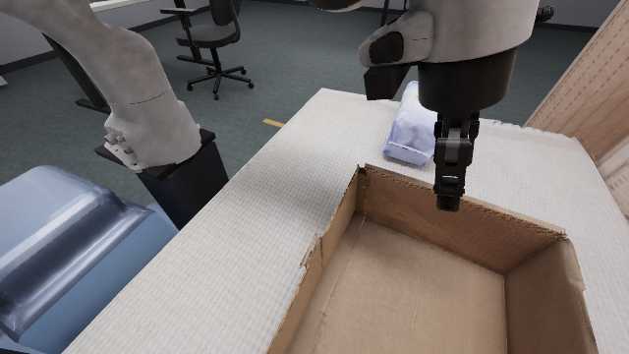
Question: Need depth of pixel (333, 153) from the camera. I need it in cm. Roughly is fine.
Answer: 56

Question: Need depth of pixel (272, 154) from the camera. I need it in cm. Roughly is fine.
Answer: 55

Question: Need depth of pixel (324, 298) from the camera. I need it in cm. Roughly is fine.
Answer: 33

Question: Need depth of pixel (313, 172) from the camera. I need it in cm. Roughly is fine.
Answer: 51

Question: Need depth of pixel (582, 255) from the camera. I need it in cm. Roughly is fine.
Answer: 38

